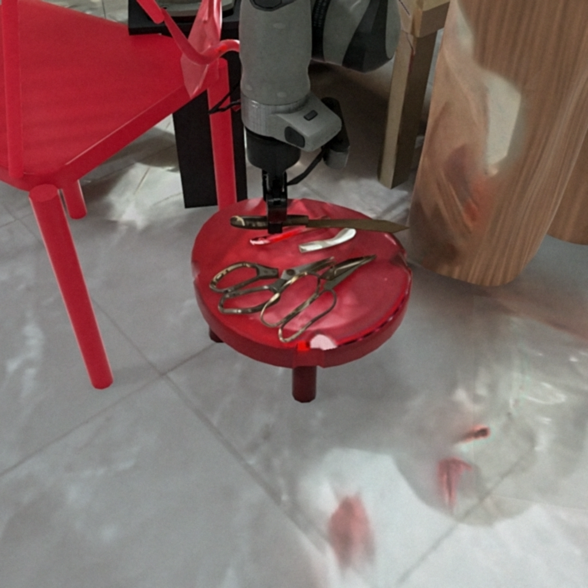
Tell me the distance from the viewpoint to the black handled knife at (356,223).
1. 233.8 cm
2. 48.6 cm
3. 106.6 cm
3. 106.6 cm
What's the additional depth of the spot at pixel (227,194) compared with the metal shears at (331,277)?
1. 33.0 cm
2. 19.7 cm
2. 19.7 cm
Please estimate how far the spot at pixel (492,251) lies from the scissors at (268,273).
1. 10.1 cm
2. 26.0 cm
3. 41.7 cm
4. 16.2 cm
3. 41.7 cm
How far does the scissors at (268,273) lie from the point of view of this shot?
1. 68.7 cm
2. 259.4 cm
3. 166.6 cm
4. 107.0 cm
4. 107.0 cm
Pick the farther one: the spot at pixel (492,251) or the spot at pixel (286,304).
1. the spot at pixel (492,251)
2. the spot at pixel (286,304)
1. the spot at pixel (492,251)
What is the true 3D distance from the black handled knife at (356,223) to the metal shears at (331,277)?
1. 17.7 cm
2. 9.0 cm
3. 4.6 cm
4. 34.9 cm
2. 9.0 cm
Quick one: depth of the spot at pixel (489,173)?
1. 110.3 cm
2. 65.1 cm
1. 110.3 cm
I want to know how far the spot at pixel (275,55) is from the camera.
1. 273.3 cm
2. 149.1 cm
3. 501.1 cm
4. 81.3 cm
4. 81.3 cm
